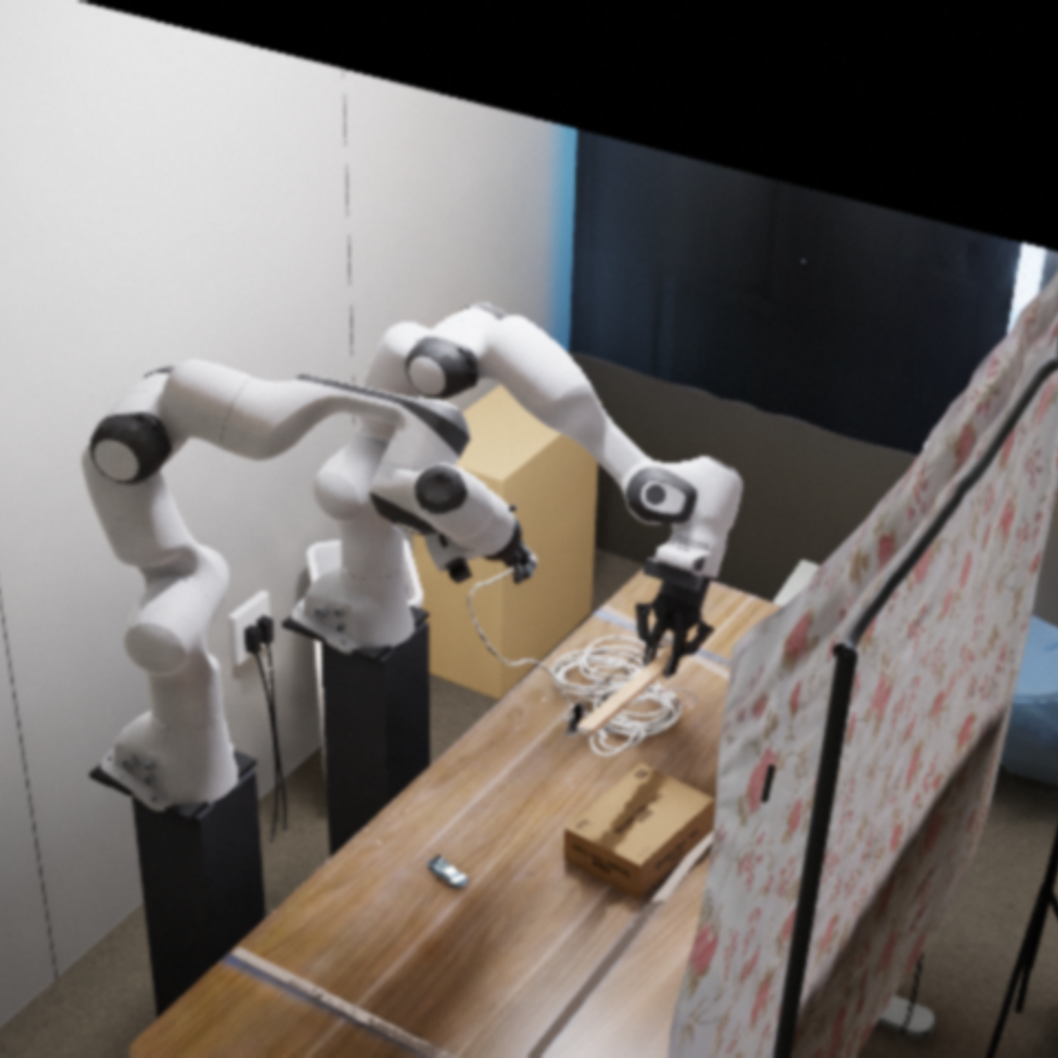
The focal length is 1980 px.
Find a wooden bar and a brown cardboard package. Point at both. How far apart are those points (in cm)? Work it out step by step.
Wooden bar: pixel (644, 682), depth ≈ 309.0 cm
Brown cardboard package: pixel (640, 838), depth ≈ 303.3 cm
Gap in the image plane ≈ 23.5 cm
Depth gap = 309.0 − 303.3 = 5.7 cm
Straight-line distance = √(gap in the image plane² + depth gap²) = √(23.5² + 5.7²) = 24.2 cm
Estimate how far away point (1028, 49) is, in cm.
155.0
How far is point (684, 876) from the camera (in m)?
3.067
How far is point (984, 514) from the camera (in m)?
3.032
